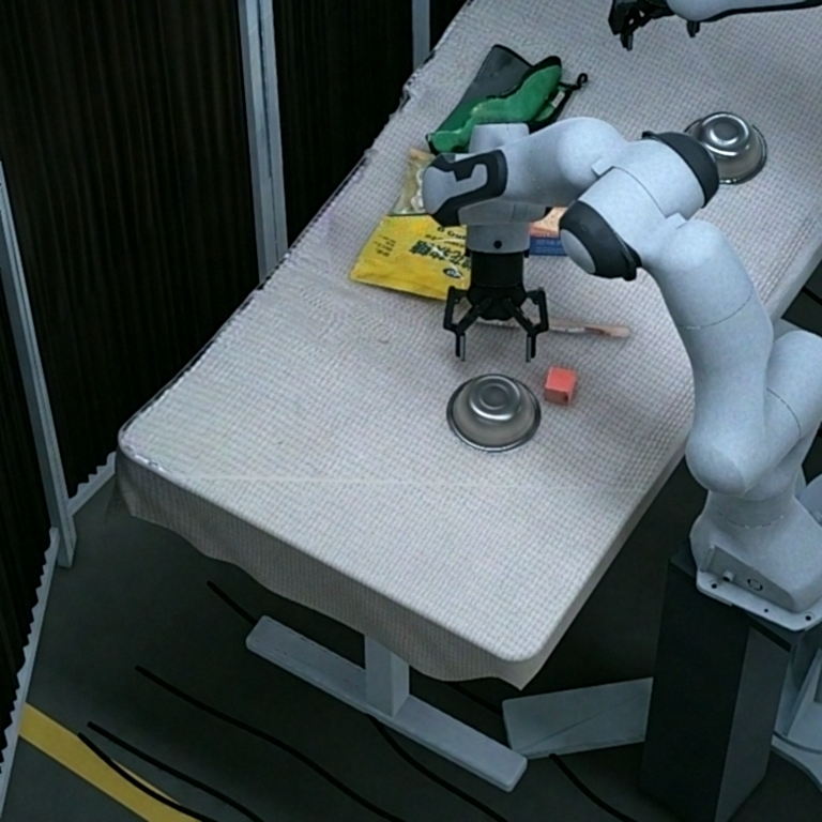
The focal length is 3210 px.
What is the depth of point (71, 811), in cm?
497.0
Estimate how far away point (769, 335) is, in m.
3.994
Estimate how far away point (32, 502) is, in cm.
489.4
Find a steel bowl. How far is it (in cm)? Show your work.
Location: (486, 416)
Edges: (446, 413), (541, 413)
Span in the image = 541 - 446 = 95 px
True span ~ 13.3 cm
Depth = focal length * true span / span in the image = 3210 * 13.3 / 95 = 449.4 cm
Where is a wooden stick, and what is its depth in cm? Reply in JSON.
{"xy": [581, 328], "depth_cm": 456.8}
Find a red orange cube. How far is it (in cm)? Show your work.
Location: (557, 391)
Edges: (554, 403), (563, 369)
Span in the image = sqrt((563 - 554)**2 + (403 - 369)**2) = 35 px
True span ~ 5.0 cm
Depth = focal length * true span / span in the image = 3210 * 5.0 / 35 = 458.6 cm
